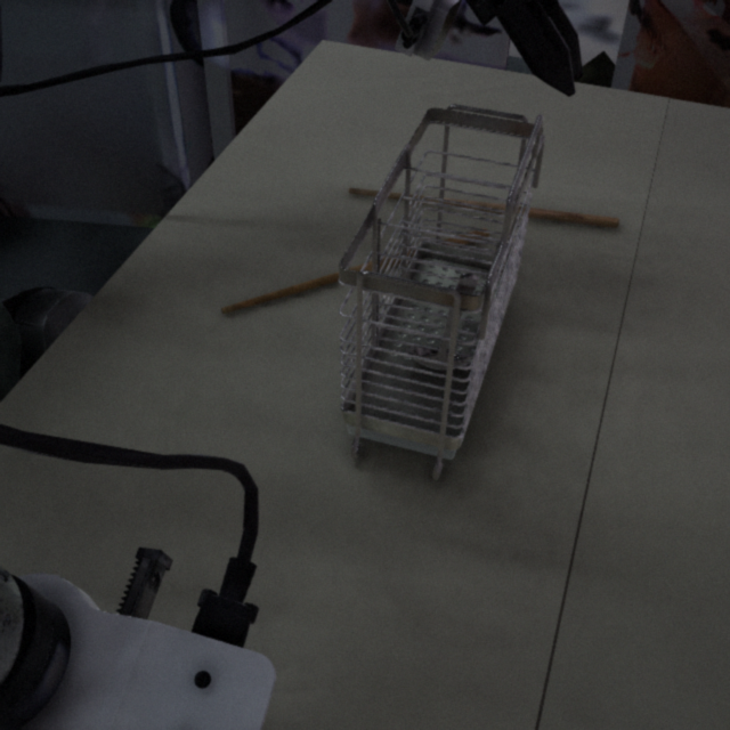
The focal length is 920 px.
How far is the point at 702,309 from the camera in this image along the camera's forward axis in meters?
0.724

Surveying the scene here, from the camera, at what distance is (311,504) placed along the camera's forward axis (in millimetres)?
578

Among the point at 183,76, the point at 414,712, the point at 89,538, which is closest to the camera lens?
the point at 414,712

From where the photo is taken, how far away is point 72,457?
0.891 feet

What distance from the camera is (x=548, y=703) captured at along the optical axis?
1.590ft

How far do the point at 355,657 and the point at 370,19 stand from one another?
1.592 metres

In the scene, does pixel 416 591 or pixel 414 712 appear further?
pixel 416 591

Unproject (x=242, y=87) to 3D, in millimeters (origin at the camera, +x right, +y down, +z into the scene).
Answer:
(-263, -596, 1981)

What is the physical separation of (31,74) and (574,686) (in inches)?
70.39

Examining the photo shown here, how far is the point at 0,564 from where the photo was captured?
0.542 m

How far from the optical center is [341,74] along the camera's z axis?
1.009m

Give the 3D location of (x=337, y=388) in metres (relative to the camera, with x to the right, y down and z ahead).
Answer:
(-0.020, 0.017, 0.653)

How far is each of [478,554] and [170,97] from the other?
156.8cm

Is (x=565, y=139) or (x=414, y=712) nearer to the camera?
(x=414, y=712)

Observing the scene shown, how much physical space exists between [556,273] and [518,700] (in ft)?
1.236

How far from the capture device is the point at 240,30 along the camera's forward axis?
74.58 inches

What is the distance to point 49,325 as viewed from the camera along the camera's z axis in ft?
2.713

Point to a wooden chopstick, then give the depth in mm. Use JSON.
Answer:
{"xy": [314, 284], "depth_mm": 731}

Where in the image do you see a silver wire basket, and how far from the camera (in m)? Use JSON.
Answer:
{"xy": [421, 400], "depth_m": 0.615}
